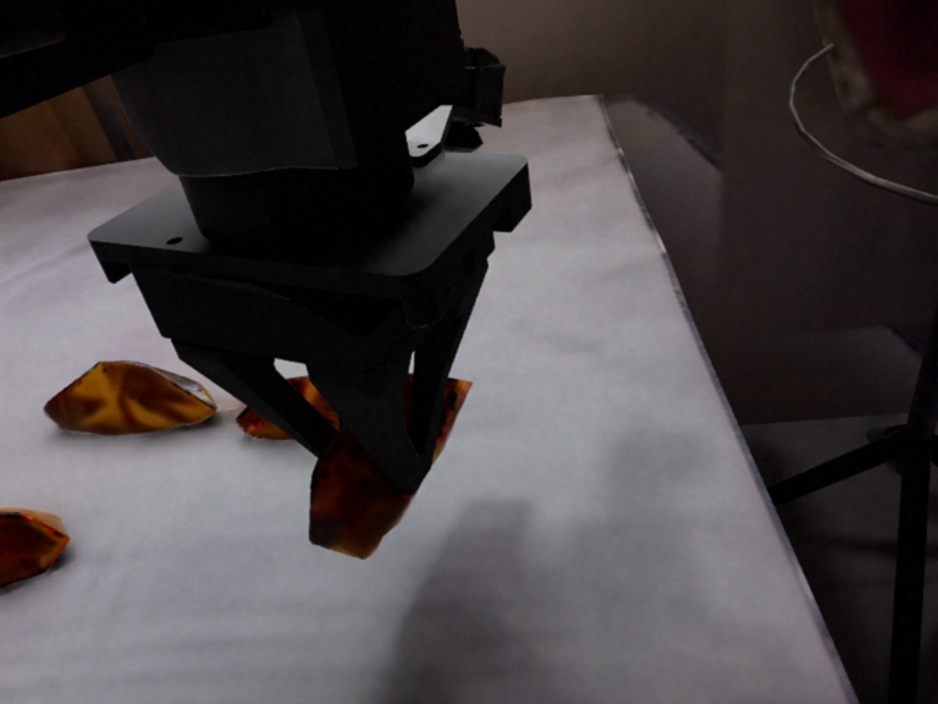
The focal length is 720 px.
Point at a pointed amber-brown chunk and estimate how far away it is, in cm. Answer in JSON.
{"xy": [110, 400], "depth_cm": 36.7}
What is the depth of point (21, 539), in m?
0.298
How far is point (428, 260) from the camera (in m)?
0.150
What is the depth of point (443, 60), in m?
0.167
